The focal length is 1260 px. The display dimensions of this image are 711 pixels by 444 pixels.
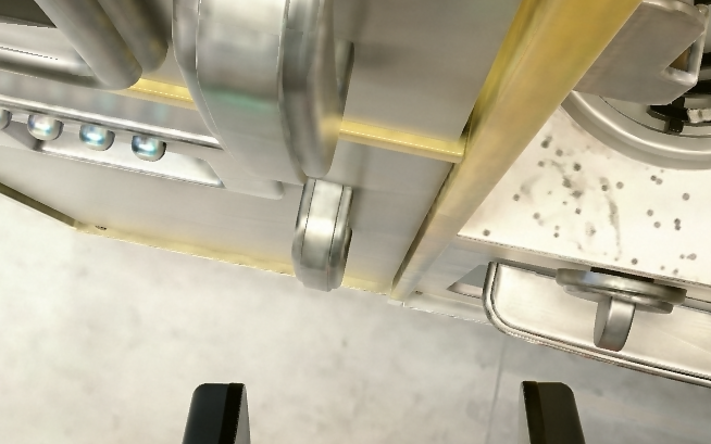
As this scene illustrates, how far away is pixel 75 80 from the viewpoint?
0.281m

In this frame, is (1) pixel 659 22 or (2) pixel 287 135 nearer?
(2) pixel 287 135

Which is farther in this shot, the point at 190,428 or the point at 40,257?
the point at 40,257

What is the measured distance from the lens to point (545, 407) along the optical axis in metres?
0.154

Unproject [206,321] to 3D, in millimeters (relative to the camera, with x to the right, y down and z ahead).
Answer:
(-127, 85, 1068)

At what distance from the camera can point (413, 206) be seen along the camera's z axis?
49.0cm

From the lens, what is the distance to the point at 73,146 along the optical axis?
0.534 meters

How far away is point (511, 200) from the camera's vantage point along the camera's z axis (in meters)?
0.508

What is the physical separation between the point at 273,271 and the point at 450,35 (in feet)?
2.661

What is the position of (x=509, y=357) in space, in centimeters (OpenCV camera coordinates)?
(13.1, 11.5, 106.5)

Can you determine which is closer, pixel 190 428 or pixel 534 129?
pixel 190 428

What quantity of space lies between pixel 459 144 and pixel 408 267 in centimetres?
35.6

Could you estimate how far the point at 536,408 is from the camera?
0.154 m

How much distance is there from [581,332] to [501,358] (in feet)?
1.437

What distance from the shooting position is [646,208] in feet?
1.665

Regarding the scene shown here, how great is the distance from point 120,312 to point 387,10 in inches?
34.88

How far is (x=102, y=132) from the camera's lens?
425 millimetres

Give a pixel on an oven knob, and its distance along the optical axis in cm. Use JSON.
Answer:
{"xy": [610, 339], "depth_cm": 54.1}
